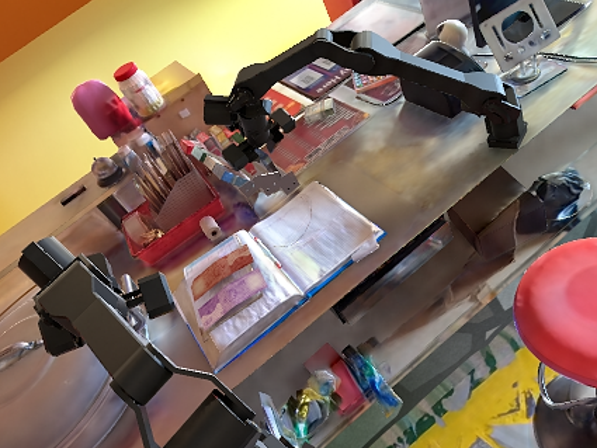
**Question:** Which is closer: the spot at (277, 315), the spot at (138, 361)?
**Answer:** The spot at (138, 361).

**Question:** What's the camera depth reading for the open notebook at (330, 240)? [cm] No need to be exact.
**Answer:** 108 centimetres.

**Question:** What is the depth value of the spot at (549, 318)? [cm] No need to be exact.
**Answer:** 106 centimetres.

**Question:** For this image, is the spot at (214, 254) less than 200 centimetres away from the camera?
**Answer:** Yep.

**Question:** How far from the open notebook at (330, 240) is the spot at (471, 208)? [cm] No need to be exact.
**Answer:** 52 centimetres.

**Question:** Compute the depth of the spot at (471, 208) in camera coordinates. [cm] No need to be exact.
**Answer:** 139 centimetres.

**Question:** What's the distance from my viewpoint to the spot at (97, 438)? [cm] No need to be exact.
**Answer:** 99 centimetres.

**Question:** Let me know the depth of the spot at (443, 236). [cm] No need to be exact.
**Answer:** 112 centimetres.

